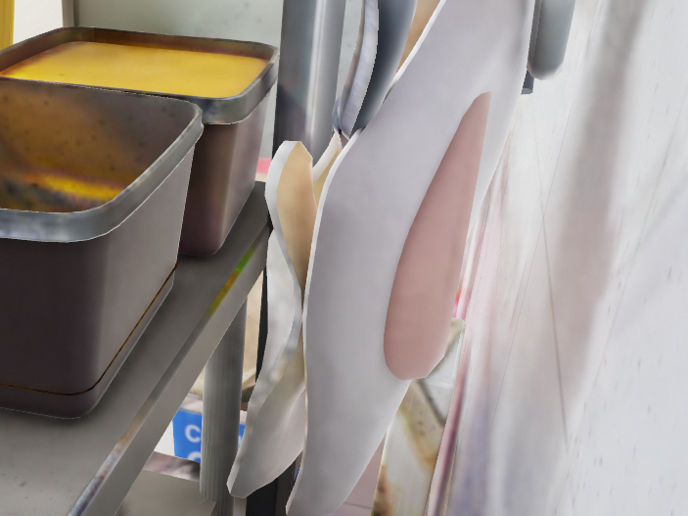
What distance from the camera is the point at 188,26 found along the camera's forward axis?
1.970 metres

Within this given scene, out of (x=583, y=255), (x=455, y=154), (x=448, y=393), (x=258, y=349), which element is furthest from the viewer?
(x=448, y=393)

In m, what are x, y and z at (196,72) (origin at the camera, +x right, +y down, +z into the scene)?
(-0.115, -0.144, 0.617)

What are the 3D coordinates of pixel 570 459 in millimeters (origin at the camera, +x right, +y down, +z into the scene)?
(104, 93, 370)

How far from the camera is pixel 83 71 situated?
59.4 centimetres

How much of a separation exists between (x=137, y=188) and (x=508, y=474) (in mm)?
338

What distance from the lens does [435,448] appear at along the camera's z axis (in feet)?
3.730

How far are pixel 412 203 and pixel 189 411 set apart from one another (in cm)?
98.2

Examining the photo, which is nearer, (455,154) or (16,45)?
(455,154)

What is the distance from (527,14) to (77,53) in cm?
38.5

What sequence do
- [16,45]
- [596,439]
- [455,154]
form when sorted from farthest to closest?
[16,45] → [455,154] → [596,439]

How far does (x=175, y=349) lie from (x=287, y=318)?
105 mm

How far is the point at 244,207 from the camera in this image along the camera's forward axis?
2.212ft

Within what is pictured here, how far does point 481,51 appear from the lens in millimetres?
375

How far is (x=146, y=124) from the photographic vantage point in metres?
0.510

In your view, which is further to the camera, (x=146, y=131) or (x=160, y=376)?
(x=146, y=131)

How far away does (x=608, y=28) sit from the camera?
1.619ft

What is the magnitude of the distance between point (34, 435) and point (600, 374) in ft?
0.892

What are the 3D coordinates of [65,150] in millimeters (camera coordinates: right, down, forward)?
(-185, -72, 523)

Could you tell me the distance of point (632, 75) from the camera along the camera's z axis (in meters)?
0.393

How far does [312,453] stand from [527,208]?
16.93 inches

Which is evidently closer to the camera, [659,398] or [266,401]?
[659,398]

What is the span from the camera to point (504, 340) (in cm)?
75.6
